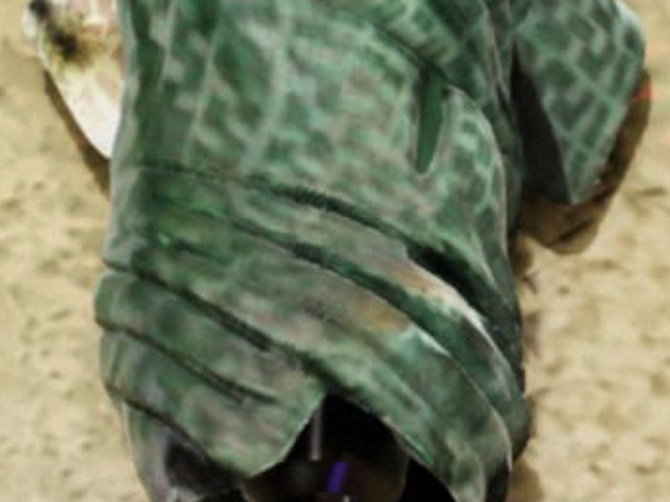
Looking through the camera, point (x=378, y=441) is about 484 millimeters away.
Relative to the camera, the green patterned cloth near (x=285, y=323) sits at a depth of 467 millimeters.
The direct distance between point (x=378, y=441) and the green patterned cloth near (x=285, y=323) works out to 30 millimeters.
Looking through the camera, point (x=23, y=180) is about 541 millimeters away.
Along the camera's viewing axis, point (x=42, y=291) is 531 millimeters out.
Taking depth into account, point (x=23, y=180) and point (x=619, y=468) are 117 millimeters apart.
